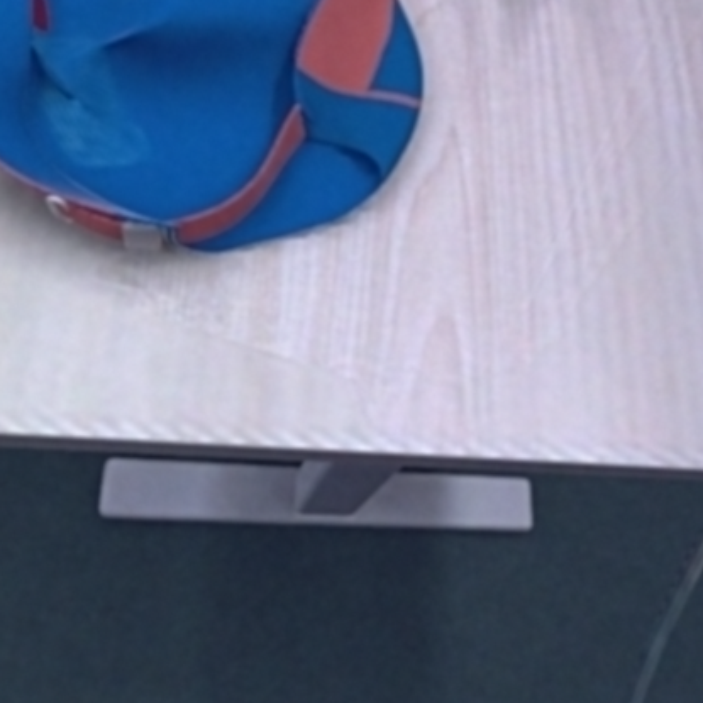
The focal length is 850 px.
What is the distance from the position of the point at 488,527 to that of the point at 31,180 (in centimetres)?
81.4

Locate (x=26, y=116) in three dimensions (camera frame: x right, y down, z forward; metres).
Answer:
(-0.116, -0.084, 0.312)

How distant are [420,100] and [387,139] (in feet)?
0.088

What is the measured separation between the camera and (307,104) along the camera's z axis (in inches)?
13.14

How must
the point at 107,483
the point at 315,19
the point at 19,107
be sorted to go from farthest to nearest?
the point at 107,483, the point at 315,19, the point at 19,107

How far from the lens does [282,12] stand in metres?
0.330

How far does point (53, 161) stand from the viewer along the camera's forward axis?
1.035 ft

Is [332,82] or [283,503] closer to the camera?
[332,82]

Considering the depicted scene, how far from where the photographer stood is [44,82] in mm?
314

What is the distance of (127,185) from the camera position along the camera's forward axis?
321 mm

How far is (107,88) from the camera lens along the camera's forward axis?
0.323 meters

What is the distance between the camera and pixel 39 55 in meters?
0.309

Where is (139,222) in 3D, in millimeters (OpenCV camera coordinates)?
(-71, -44, 293)

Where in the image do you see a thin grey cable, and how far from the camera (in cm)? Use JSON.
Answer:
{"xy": [676, 602], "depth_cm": 37.3}

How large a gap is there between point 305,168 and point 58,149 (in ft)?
0.297

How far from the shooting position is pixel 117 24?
32.1cm

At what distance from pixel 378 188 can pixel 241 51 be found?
0.074 meters

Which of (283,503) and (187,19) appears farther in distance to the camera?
(283,503)
